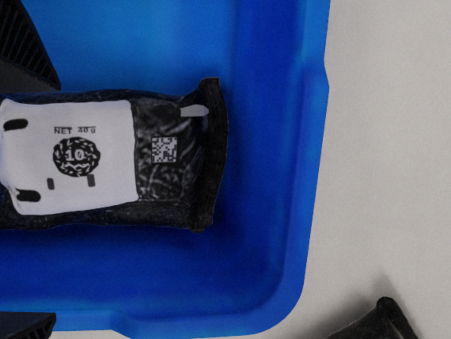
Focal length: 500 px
The distance separating the black packet seen at (x=60, y=182) from the fingertips is 44 millimetres.
Viewed through the wrist-mounted camera, the point at (x=202, y=330) is displaced vertically from the gripper's boresight by 57 millimetres down.
For the TCP to aim directly at the point at (x=348, y=213), the required in-plane correction is 134 millimetres right and 7 millimetres down.
The hand-frame displacement from the fingertips to the point at (x=418, y=97) is 176 millimetres right, 63 millimetres up and 121 millimetres forward.
Compared with the fingertips, the point at (x=202, y=330) sits off to the side by 58 millimetres right.
Moving straight along its axis, the tool tip reaches the level of the point at (x=202, y=330) after 36 millimetres.
